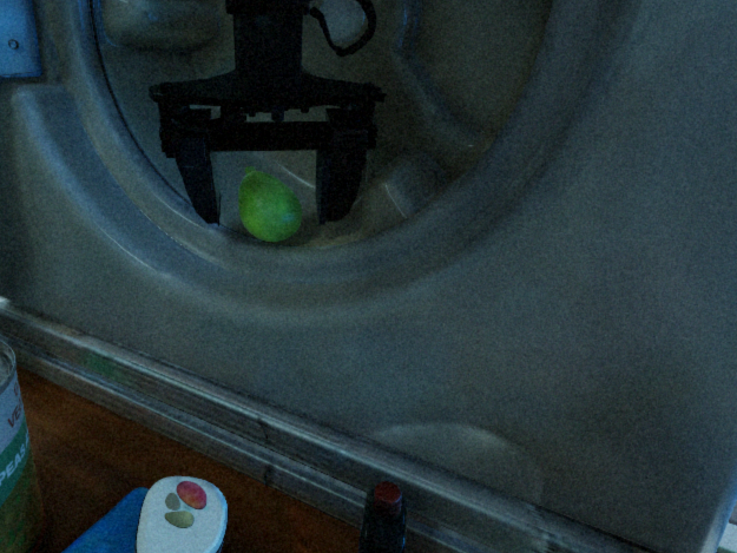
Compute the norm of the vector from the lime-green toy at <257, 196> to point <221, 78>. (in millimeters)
The direct distance between the lime-green toy at <257, 196> and point <221, 78> works out to 57 millimetres.

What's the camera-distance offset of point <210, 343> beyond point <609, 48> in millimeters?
In this image, point <210, 343> is behind point <609, 48> by roughly 99 millimetres.

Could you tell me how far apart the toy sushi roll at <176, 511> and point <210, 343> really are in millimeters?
Measured in 3D, the distance from the toy sushi roll at <176, 511> to point <210, 343> is 75 millimetres.

